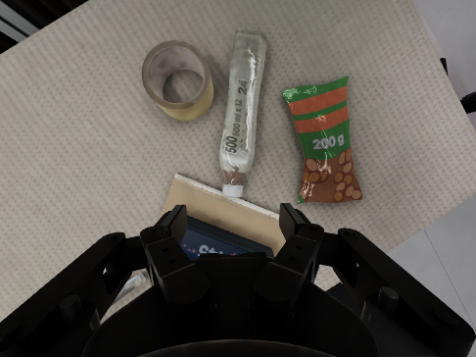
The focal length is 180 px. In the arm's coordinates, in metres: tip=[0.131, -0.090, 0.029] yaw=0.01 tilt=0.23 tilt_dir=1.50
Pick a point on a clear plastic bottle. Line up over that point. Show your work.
Clear plastic bottle: at (241, 137)
Spot straight below the gripper: (232, 196)
Error right in the picture ~ 0.014 m
Error up in the picture ~ 0.082 m
Picture right, in the arm's axes = (cos(yaw), sin(yaw)) = (cos(0.01), sin(0.01)) = (1.000, 0.010)
Picture up, in the arm's axes = (-sin(yaw), cos(yaw)) = (-0.010, 1.000)
Move = error right * picture right + error up * picture up = 0.014 * (1.000, 0.010) + 0.082 * (-0.010, 1.000) = (0.013, 0.082) m
Target = tip + move = (0.131, -0.090) + (0.013, 0.082) = (0.144, -0.008) m
Length of the move = sqrt(0.013**2 + 0.082**2) = 0.083 m
Lined up before the move (within 0.02 m)? 0.083 >= 0.02, so no
